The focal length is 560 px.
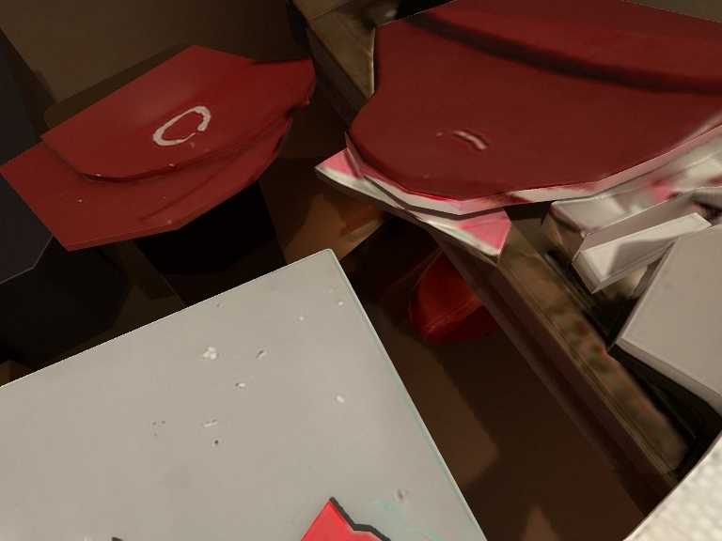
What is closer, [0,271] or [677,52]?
[677,52]

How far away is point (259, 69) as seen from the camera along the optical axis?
0.660 meters

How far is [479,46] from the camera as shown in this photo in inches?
15.15

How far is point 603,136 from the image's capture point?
32.1 centimetres

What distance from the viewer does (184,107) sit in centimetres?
64.0

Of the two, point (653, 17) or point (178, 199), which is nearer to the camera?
point (653, 17)

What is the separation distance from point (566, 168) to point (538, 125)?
39 millimetres

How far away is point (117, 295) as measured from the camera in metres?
0.940

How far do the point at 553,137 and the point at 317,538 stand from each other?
26.4cm

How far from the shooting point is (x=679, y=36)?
366 mm

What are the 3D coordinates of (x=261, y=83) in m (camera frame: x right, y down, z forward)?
(-0.115, -0.218, 0.650)

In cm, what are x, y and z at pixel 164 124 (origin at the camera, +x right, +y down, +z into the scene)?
(-22.3, -16.5, 63.1)

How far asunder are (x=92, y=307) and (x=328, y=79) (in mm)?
614

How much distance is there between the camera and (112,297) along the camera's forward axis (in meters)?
0.928

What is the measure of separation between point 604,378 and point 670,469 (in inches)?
2.02

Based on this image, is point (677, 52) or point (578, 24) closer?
point (677, 52)

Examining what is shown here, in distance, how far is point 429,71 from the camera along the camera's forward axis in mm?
375
